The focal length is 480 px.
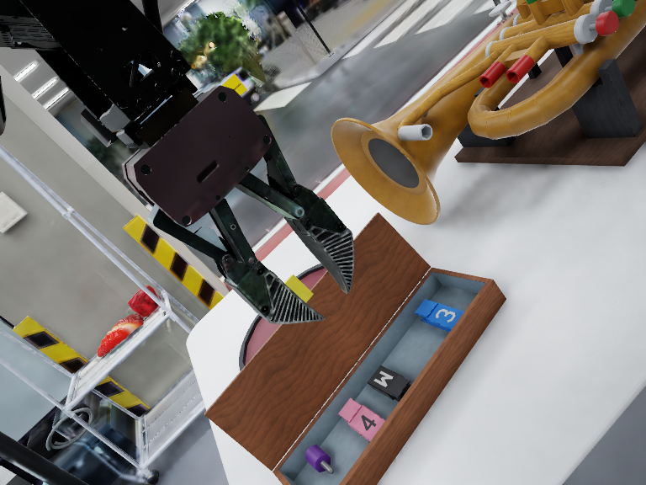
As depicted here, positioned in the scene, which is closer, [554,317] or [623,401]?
[623,401]

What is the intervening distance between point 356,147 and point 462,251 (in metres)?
0.18

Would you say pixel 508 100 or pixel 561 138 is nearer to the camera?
pixel 561 138

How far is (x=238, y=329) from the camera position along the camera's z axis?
699 mm

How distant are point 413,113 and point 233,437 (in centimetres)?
35.5

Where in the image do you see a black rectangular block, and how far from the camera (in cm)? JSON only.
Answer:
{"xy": [399, 386], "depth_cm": 39.5}

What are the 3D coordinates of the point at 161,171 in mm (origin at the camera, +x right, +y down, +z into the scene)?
(-88, -39, 266)

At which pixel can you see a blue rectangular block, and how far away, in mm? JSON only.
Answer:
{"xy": [436, 317], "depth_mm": 431}

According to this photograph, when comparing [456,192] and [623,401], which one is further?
[456,192]

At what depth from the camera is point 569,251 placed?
1.357 ft

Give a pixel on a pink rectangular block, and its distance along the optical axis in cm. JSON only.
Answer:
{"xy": [365, 425], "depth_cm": 39.2}

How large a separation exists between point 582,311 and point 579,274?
3.9 cm

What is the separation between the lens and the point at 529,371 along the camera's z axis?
1.162ft

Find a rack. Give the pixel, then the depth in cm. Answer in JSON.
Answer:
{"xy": [186, 411], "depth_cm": 210.9}

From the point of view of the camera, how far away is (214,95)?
10.79 inches

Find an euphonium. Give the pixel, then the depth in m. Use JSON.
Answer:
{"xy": [397, 152], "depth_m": 0.529}

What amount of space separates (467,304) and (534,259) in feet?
0.24

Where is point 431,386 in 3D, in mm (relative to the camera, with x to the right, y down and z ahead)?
(86, 114, 383)

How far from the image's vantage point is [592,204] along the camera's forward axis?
437 mm

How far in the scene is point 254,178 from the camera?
306 millimetres

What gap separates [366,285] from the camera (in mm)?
447

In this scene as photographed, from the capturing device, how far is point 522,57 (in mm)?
436
